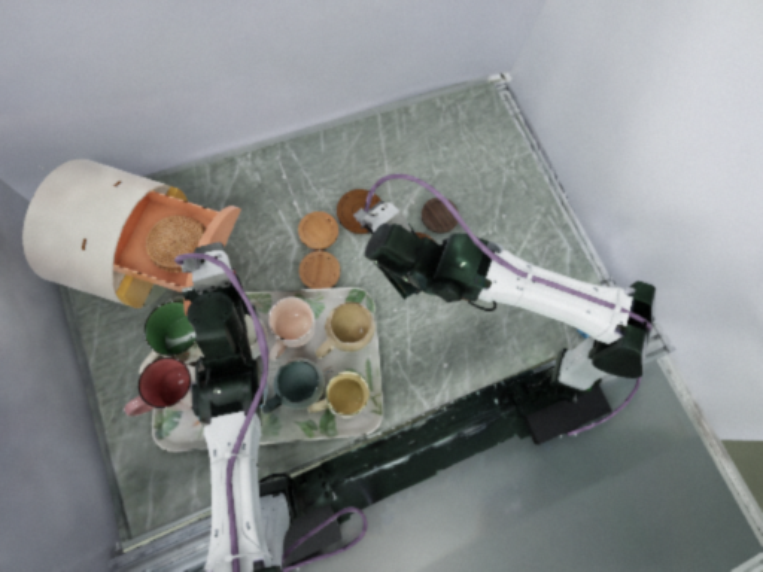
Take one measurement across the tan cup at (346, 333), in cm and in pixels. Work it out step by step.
Physical span: about 9.6 cm
Endpoints: (325, 326), (370, 341)
Apparent span = sqrt((370 - 325)^2 + (341 - 326)^2) = 47 px
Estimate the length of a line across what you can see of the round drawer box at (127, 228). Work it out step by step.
Physical span: about 22.5 cm
Endpoints: (105, 298), (144, 177)
Apparent span = sqrt((144 - 105)^2 + (298 - 177)^2) = 127 px
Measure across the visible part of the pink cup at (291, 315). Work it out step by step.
Physical span: about 9.9 cm
Endpoints: (291, 296), (291, 347)
Apparent span = 347 - 296 = 51 px
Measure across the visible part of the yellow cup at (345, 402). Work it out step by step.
Physical span: about 7.8 cm
Endpoints: (326, 387), (358, 413)
Apparent span = sqrt((358 - 326)^2 + (413 - 387)^2) = 41 px
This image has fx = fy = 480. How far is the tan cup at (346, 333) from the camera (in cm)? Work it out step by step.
Depth = focal length * physical span / apparent span = 480 * 9.6 / 47 = 98.0 cm
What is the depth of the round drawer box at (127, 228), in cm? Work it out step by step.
Depth = focal length * physical span / apparent span = 480 * 22.5 / 127 = 85.0 cm
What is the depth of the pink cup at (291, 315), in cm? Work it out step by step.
Depth = focal length * physical span / apparent span = 480 * 9.9 / 51 = 93.2 cm
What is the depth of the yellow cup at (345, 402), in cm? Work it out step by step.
Depth = focal length * physical span / apparent span = 480 * 7.8 / 41 = 91.3 cm
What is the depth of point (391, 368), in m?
1.015
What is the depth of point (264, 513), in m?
0.707
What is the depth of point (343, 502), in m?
0.926
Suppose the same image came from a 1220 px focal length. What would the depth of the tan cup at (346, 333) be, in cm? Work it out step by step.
Depth = focal length * physical span / apparent span = 1220 * 9.6 / 47 = 249.2 cm
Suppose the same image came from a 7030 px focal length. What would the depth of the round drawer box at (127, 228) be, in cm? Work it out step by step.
Depth = focal length * physical span / apparent span = 7030 * 22.5 / 127 = 1245.5 cm
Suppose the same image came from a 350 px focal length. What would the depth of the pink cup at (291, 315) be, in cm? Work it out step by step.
Depth = focal length * physical span / apparent span = 350 * 9.9 / 51 = 67.9 cm
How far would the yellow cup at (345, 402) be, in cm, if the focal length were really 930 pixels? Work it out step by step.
Depth = focal length * physical span / apparent span = 930 * 7.8 / 41 = 176.9 cm
